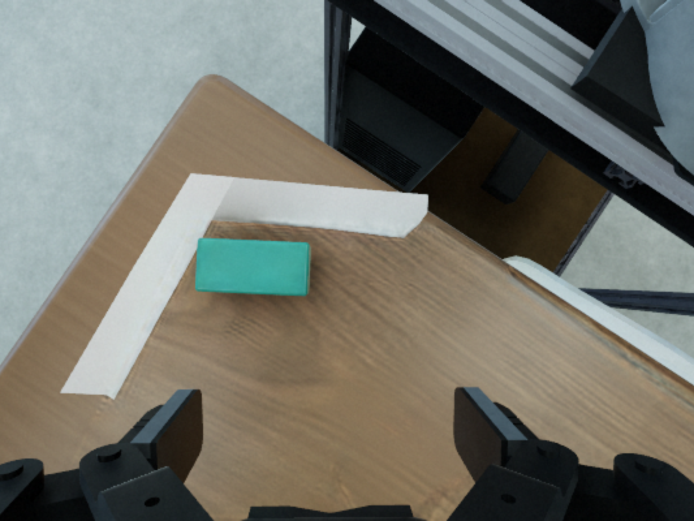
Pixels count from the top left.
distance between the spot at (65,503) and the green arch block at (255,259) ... 14.3 centimeters
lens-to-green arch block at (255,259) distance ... 21.8 centimeters
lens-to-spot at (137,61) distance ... 91.2 centimeters
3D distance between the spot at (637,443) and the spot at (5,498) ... 30.5 centimeters
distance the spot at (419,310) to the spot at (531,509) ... 18.2 centimeters
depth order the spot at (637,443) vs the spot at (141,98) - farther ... The spot at (141,98)
